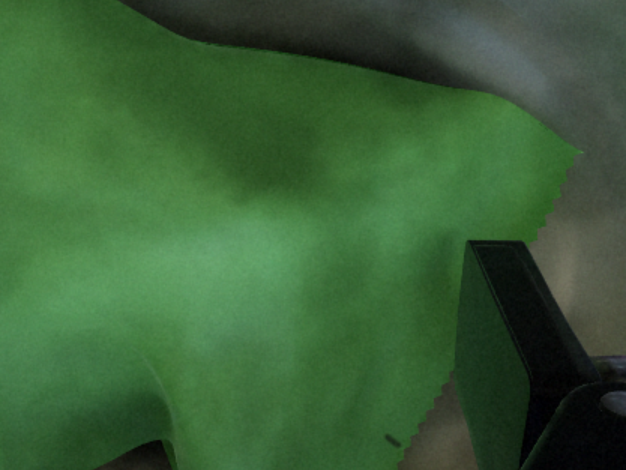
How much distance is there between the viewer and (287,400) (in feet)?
0.48

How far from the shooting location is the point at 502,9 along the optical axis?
0.458 feet

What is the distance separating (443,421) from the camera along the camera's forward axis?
0.17 metres

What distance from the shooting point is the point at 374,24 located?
0.15 meters

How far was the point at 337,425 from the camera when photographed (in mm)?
163

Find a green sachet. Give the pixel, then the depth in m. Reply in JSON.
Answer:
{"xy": [110, 323], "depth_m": 0.137}

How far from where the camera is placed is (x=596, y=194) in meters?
0.15

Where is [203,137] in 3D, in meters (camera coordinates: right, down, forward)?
(-0.013, -0.012, 0.121)

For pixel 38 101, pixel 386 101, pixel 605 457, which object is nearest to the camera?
pixel 605 457

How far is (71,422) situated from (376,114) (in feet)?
0.22

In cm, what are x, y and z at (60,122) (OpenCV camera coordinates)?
(-3.0, -1.3, 11.6)

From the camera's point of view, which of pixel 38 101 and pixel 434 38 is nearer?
pixel 38 101

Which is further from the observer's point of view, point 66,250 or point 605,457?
point 66,250

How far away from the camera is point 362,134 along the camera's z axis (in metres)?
0.14

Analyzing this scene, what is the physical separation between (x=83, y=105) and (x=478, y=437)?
0.200ft

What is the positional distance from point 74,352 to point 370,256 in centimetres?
4.6

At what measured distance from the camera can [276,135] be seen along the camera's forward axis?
0.13 metres

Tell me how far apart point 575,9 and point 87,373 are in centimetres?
8.6
